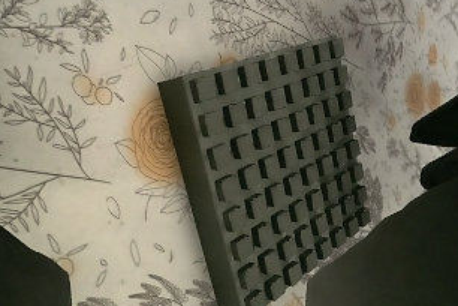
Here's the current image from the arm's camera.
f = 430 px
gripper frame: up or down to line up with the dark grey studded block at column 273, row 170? Move down.
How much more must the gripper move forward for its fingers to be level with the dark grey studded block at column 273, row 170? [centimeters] About 12.7 centimeters along the axis.
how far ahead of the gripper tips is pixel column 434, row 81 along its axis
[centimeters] 33.5 centimeters.
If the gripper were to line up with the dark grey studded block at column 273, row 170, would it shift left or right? I'd say right.
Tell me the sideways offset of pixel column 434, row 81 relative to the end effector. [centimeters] Should be 22.9 centimeters to the right.
